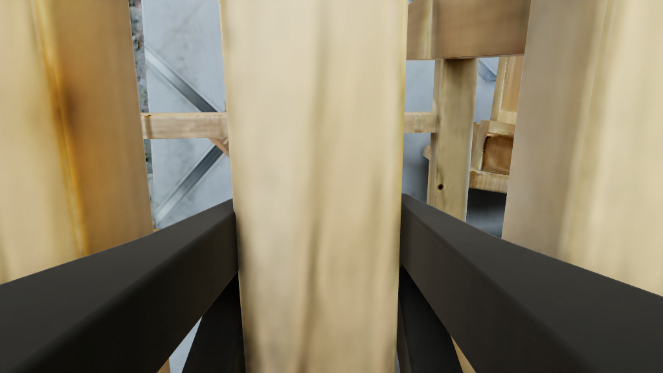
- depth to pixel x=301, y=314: 7 centimeters.
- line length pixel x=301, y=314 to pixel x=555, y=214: 4 centimeters.
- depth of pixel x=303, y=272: 6 centimeters.
